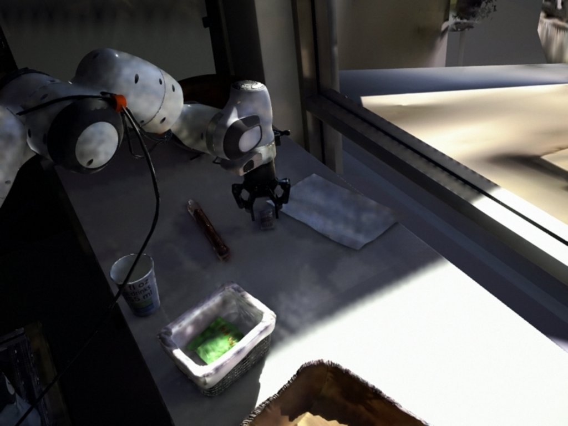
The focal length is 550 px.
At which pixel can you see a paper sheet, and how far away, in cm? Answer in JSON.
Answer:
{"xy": [368, 217], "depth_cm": 132.1}

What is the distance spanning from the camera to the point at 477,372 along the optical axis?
957 mm

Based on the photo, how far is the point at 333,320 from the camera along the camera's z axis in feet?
3.557

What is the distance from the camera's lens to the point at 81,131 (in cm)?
72.1

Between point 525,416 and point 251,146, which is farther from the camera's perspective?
point 251,146

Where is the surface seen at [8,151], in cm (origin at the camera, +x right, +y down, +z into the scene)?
(-35.8, -8.0, 71.0)

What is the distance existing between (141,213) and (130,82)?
2.189 ft

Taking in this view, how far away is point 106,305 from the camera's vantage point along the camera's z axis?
2.098 meters

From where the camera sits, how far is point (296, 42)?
1.656 meters

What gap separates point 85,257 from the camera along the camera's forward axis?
76.59 inches

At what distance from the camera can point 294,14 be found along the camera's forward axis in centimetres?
160.0

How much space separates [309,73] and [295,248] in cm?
68.5

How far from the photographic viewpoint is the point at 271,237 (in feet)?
4.281

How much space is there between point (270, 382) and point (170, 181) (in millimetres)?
749

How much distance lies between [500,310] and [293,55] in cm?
100.2

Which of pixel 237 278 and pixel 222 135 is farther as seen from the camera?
pixel 237 278

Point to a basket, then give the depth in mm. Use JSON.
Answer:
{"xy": [249, 314], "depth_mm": 1064}

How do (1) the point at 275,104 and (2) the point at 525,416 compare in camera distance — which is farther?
(1) the point at 275,104

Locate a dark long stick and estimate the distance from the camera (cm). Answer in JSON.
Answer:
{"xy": [218, 246], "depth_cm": 127.6}

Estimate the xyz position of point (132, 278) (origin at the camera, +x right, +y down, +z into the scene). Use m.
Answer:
(-0.319, 0.139, 1.155)
